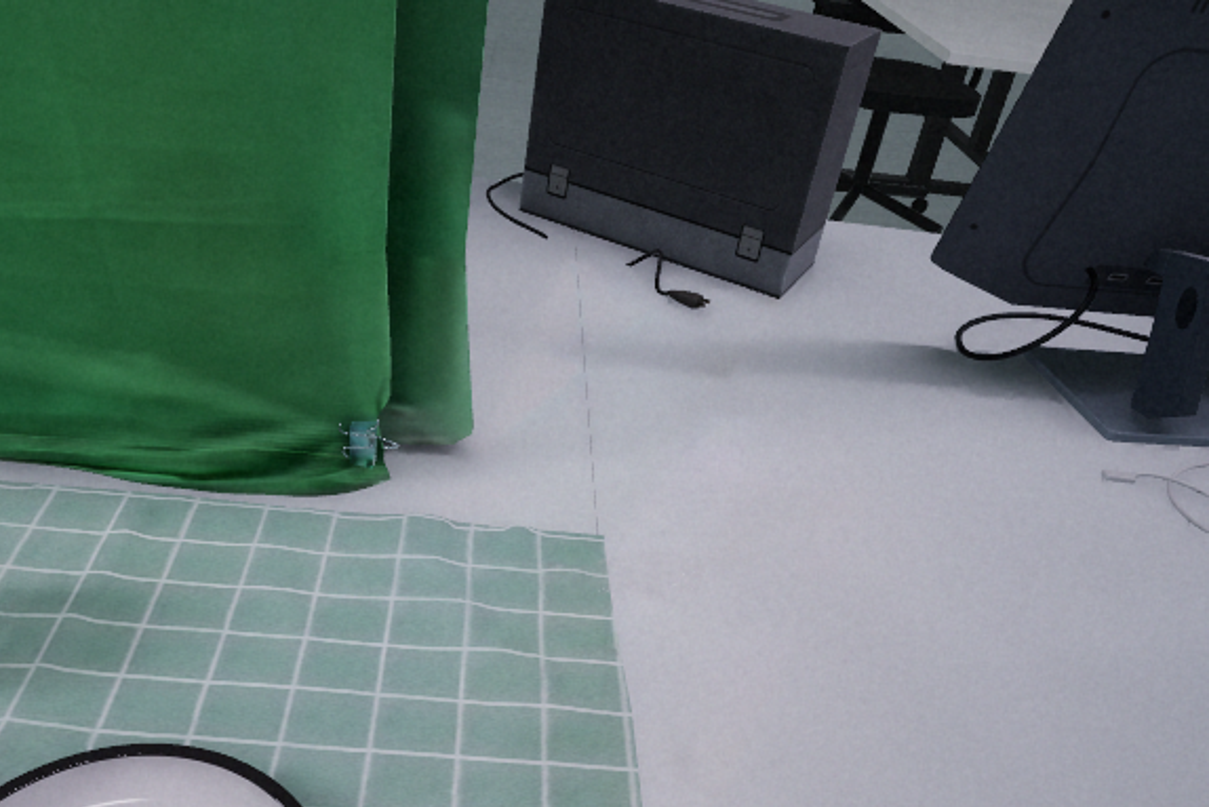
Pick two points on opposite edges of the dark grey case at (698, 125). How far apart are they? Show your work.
True span ≈ 34.2 cm
Endpoints: (535, 78), (842, 168)
Span in the image = √((842 − 535)² + (168 − 78)²) = 320 px
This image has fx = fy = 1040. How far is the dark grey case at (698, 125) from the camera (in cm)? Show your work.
Distance from the camera = focal length × true span ÷ span in the image = 1040 × 34.2 ÷ 320 = 111.2 cm
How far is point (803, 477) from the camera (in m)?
0.82
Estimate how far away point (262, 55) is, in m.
0.59
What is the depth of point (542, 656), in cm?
62.6
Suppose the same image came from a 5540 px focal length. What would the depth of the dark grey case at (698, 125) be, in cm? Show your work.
Distance from the camera = focal length × true span ÷ span in the image = 5540 × 34.2 ÷ 320 = 592.1 cm
